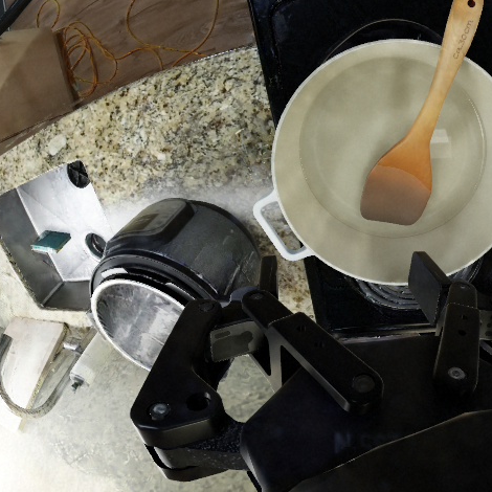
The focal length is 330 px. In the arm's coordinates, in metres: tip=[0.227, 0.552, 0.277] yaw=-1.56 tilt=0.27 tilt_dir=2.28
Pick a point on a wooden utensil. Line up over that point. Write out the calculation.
Wooden utensil: pixel (403, 157)
Where the gripper would land: (347, 151)
Gap right in the picture ≈ 0.062 m
Gap up in the picture ≈ 0.002 m
Picture right, in the arm's axes = (cos(yaw), sin(yaw)) = (cos(-1.56), sin(-1.56)) = (0.011, -1.000)
Picture up, in the arm's axes = (-sin(yaw), cos(yaw)) = (1.000, 0.011)
Move = gap right * picture right + gap up * picture up = 0.062 * (0.011, -1.000) + 0.002 * (1.000, 0.011) = (0.003, -0.062) m
Target = tip + move = (0.227, 0.552) + (0.003, -0.062) = (0.230, 0.490) m
Distance to move = sqrt(0.003^2 + (-0.062)^2) = 0.062 m
Lined up to begin with (within 0.02 m)? 0.062 >= 0.02, so no
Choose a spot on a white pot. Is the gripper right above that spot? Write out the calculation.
White pot: pixel (345, 175)
Where the gripper would land: (347, 151)
Gap right in the picture ≈ 0.000 m
Gap up in the picture ≈ -0.029 m
Picture right, in the arm's axes = (cos(yaw), sin(yaw)) = (cos(-1.56), sin(-1.56)) = (0.011, -1.000)
Picture up, in the arm's axes = (-sin(yaw), cos(yaw)) = (1.000, 0.011)
Move = gap right * picture right + gap up * picture up = 0.000 * (0.011, -1.000) + (-0.029) * (1.000, 0.011) = (-0.029, 0.000) m
Target = tip + move = (0.227, 0.552) + (-0.029, 0.000) = (0.198, 0.552) m
Distance to move = sqrt((-0.029)^2 + 0.000^2) = 0.029 m
Lined up (within 0.02 m)? 0.029 >= 0.02, so no
